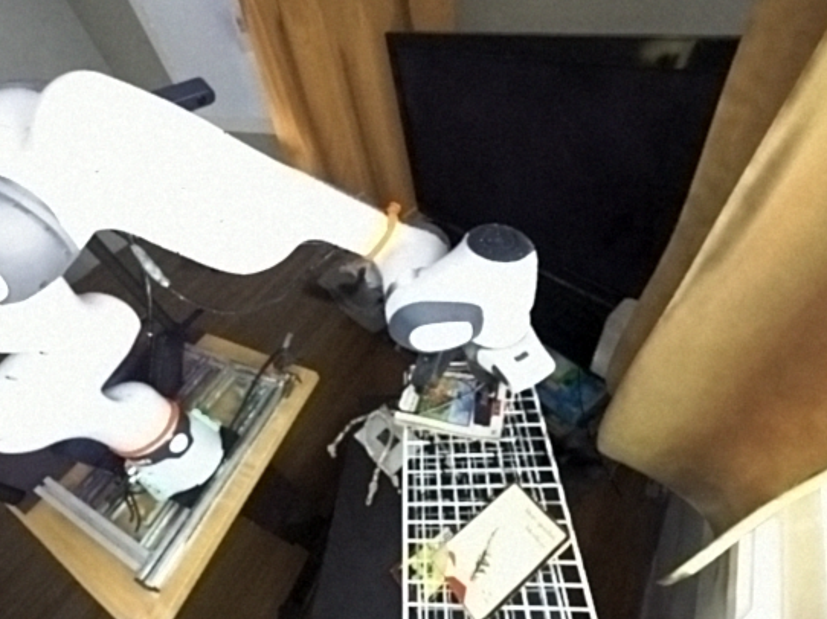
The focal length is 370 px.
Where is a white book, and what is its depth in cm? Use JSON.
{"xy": [524, 526], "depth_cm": 54.2}
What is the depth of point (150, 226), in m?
0.286
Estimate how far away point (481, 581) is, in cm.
50.9
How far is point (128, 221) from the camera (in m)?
0.286
